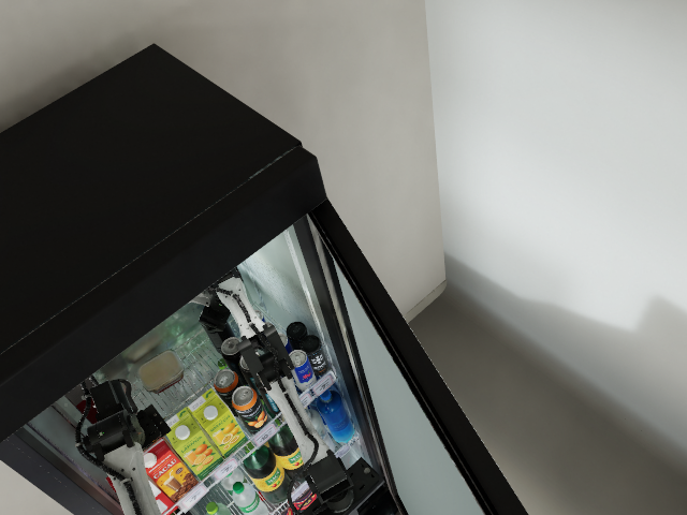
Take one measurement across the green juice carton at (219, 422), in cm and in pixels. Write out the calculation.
Actual size ≈ 7.4 cm
Endpoints: (206, 432), (232, 413)
Apparent size = √((232 − 206)² + (432 − 413)²) = 32 px
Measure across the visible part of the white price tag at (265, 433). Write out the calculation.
Actual size ≈ 7.4 cm
Endpoints: (253, 444), (276, 424)
Apparent size = √((276 − 253)² + (444 − 424)²) = 30 px
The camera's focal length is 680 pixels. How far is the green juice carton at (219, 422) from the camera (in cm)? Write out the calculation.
Distance from the camera = focal length × actual size ÷ apparent size = 680 × 7.4 ÷ 32 = 157.2 cm
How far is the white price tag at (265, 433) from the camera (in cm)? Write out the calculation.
Distance from the camera = focal length × actual size ÷ apparent size = 680 × 7.4 ÷ 30 = 167.7 cm
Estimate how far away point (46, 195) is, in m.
1.245
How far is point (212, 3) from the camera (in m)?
1.684
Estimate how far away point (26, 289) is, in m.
1.104
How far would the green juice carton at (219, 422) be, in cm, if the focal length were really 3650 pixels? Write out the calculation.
Distance from the camera = focal length × actual size ÷ apparent size = 3650 × 7.4 ÷ 32 = 844.1 cm
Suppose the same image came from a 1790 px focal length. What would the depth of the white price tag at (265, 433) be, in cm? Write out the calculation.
Distance from the camera = focal length × actual size ÷ apparent size = 1790 × 7.4 ÷ 30 = 441.5 cm
